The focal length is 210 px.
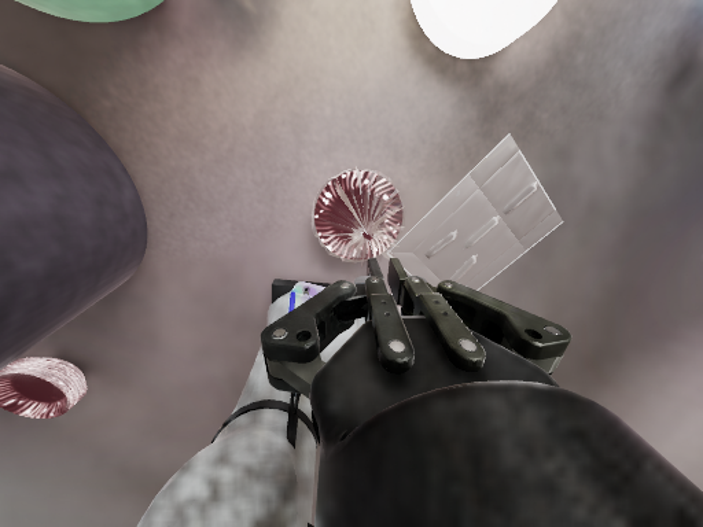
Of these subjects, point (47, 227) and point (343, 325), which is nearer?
point (343, 325)

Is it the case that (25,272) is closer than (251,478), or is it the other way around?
(251,478)

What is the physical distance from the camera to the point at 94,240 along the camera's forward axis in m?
0.292

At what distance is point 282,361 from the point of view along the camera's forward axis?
3.24 inches

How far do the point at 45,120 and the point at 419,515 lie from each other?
508 millimetres

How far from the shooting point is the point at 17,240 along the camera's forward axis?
0.697 ft

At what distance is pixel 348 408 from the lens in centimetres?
6.0

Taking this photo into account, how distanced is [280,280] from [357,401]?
0.418m

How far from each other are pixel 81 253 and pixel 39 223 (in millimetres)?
58

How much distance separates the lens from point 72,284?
276 millimetres

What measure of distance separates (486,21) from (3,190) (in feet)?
1.923

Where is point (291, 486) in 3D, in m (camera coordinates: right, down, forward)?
(-0.040, 0.151, 0.142)

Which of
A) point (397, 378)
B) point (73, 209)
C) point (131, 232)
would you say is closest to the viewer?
point (397, 378)

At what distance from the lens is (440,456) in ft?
0.105

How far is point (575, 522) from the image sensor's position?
0.078 feet

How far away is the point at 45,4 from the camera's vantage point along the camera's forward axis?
24.7 cm

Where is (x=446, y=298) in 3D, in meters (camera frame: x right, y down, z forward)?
(0.055, 0.020, 0.121)
